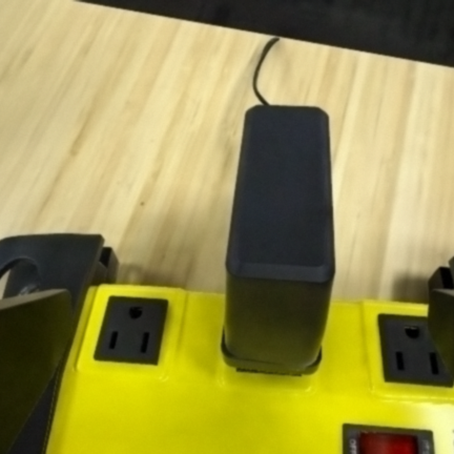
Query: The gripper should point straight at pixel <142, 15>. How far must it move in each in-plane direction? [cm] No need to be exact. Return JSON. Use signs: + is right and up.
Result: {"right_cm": -7, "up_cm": 13}
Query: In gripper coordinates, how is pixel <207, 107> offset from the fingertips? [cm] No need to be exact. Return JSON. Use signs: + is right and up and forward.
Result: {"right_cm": -2, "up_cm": 6, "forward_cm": 19}
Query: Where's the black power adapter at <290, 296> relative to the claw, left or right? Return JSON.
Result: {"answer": "right"}
